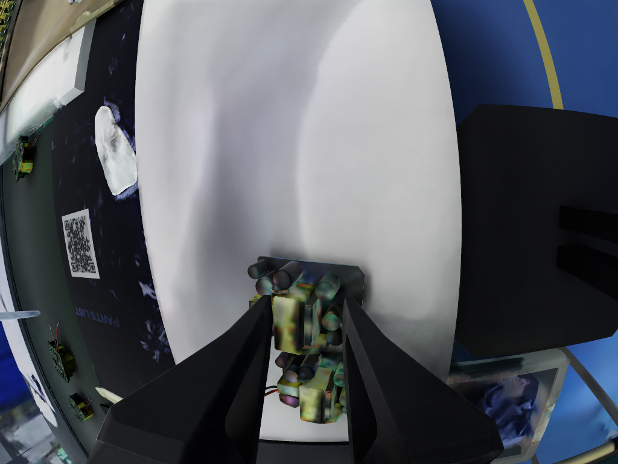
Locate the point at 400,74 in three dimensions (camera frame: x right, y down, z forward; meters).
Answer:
(0.040, -0.068, 0.108)

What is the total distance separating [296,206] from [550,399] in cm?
87.2

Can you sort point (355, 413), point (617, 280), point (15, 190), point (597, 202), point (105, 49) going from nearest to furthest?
point (355, 413), point (105, 49), point (15, 190), point (617, 280), point (597, 202)

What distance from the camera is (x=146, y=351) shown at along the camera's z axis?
0.18m

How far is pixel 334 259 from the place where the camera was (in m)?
0.13

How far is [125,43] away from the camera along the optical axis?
150mm

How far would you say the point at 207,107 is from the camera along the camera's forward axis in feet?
0.45

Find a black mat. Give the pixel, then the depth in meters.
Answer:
(99,246), 0.181 meters

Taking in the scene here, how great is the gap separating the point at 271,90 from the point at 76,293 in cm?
25.1

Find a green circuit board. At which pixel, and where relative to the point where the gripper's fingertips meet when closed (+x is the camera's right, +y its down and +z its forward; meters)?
(67,365), offset (-0.286, 0.128, 0.118)

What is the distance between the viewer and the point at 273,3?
0.12m

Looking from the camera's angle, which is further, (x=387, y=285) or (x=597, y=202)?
(x=597, y=202)

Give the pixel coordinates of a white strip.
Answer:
(50, 95)

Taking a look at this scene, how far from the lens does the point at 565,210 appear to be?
1.500 ft

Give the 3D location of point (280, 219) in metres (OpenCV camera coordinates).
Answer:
(-0.013, -0.006, 0.133)

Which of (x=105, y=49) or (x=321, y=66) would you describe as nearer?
(x=321, y=66)

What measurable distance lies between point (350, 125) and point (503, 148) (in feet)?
1.92

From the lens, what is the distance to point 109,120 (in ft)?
0.51

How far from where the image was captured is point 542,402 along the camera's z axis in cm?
52.2

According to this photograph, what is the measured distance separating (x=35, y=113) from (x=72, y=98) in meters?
0.07
